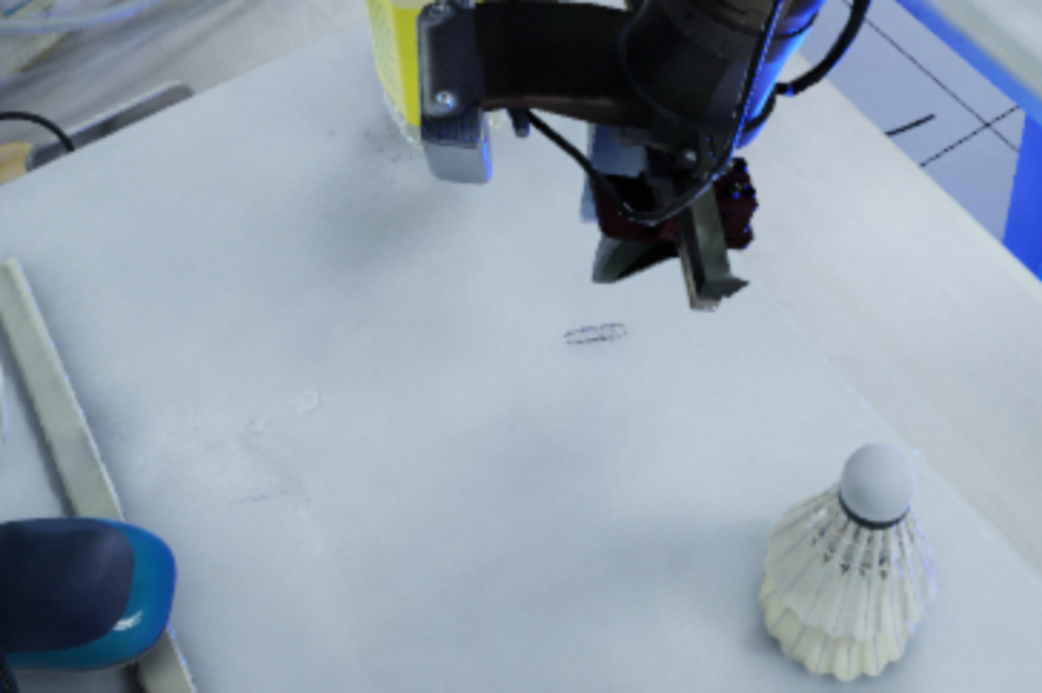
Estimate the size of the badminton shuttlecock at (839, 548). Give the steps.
Actual size ≈ 6.2 cm
Edge pixels: (764, 566), (921, 530)
Apparent size = √((921 − 764)² + (566 − 530)²) = 161 px
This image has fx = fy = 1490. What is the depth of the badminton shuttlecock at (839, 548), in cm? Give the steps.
Depth = focal length × actual size / apparent size = 1490 × 6.2 / 161 = 57.4 cm
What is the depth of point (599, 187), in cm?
52.2
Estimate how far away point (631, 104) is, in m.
0.521
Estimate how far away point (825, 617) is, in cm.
55.1
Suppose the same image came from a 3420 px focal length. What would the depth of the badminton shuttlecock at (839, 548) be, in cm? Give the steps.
Depth = focal length × actual size / apparent size = 3420 × 6.2 / 161 = 131.7 cm
